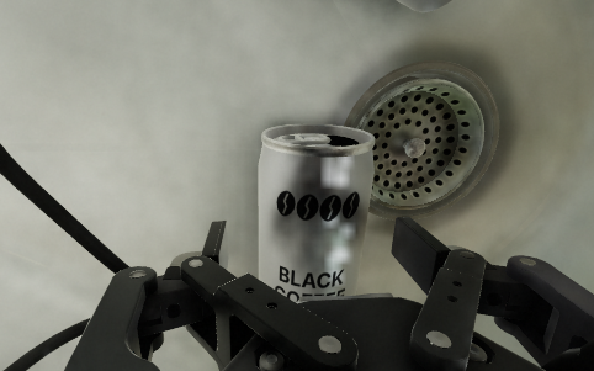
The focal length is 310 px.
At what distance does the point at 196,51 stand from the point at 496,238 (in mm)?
225

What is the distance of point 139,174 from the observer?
0.173 m

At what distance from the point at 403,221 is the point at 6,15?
0.695 feet

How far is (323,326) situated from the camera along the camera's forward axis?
0.073m

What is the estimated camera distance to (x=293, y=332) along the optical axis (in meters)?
0.070

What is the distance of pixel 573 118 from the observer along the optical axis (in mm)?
198

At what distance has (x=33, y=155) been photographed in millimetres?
158

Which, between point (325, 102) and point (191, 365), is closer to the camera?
point (325, 102)

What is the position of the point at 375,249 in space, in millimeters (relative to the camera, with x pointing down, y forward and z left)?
(45, 218, -53)

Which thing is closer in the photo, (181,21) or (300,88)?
(181,21)

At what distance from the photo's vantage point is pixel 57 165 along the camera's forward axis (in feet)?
0.533

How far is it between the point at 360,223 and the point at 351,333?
2.84 inches

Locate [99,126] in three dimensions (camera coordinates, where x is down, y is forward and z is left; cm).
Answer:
(-3.2, 16.0, 10.9)

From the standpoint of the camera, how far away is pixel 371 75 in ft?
0.577

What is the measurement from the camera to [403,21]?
168 mm

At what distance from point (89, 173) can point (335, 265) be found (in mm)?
146

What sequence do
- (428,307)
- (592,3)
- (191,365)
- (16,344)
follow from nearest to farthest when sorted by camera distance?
(428,307), (16,344), (592,3), (191,365)
